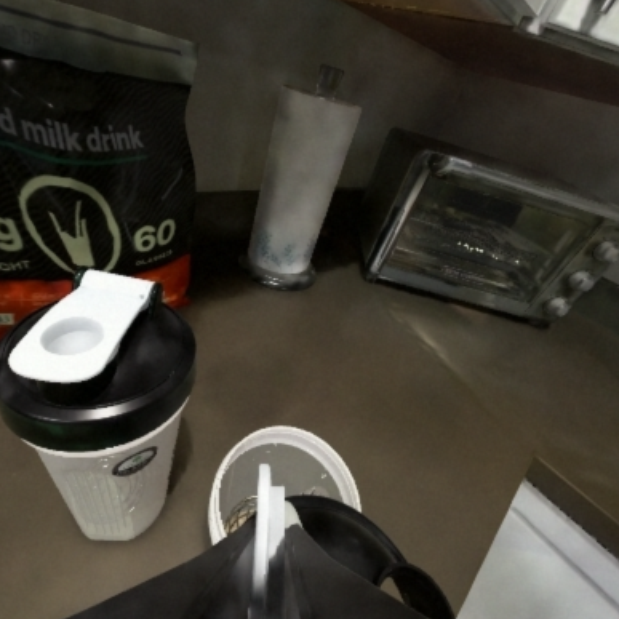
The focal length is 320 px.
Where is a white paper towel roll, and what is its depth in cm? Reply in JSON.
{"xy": [285, 235], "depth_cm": 54.8}
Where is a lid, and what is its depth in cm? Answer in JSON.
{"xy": [119, 371], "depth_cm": 14.7}
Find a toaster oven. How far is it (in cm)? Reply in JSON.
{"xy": [435, 202], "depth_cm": 58.2}
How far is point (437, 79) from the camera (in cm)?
84.3
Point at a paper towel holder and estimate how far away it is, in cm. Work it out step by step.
Position in the image: (306, 279)
Opposite edges: (238, 264), (315, 281)
Apparent size = sqrt((315 - 238)**2 + (281 - 264)**2) = 79 px
Actual size ~ 15.3 cm
Depth = focal length * actual size / apparent size = 320 * 15.3 / 79 = 62.0 cm
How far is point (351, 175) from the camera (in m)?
0.854
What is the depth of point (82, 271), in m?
0.167
